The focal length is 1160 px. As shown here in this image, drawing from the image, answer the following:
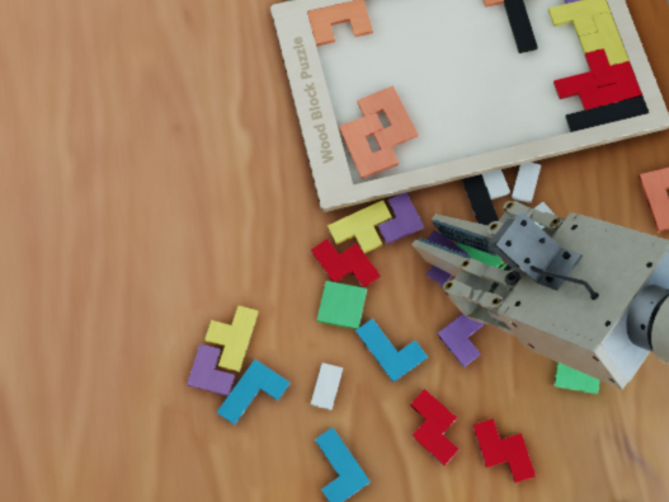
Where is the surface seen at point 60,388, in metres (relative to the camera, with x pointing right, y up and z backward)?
(-0.189, -0.095, -0.820)

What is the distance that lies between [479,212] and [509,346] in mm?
100

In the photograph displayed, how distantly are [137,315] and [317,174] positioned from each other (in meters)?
0.163

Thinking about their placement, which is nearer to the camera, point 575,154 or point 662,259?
point 662,259

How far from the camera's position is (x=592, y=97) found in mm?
856

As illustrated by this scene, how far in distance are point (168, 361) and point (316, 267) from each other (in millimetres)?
123

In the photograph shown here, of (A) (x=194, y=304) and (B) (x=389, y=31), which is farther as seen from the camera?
(B) (x=389, y=31)

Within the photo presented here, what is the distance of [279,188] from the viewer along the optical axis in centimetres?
85.9

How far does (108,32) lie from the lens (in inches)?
35.76

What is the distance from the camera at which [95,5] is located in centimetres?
91.6

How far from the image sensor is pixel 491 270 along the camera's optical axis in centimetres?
73.6

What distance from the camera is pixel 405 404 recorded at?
2.634ft

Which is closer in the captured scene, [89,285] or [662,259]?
[662,259]

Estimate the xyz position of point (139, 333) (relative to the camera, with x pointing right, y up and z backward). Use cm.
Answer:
(-13.7, -5.8, -82.9)

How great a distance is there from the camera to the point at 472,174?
2.774ft

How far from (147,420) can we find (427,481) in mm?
195

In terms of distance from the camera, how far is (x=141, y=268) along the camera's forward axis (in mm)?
845
